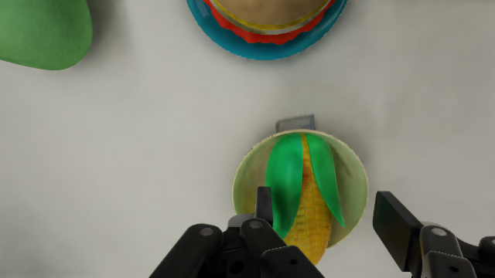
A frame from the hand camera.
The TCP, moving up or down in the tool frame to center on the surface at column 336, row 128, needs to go 2.9 centimeters up.
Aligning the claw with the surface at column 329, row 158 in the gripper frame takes 0.8 centimeters right and 1.9 centimeters up.
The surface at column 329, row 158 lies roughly 2.8 centimeters from the fingertips.
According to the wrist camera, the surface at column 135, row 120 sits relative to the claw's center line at 3.4 centimeters up.
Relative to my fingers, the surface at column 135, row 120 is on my left.
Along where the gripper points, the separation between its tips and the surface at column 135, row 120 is 5.1 centimeters.
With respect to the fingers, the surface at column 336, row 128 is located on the right.
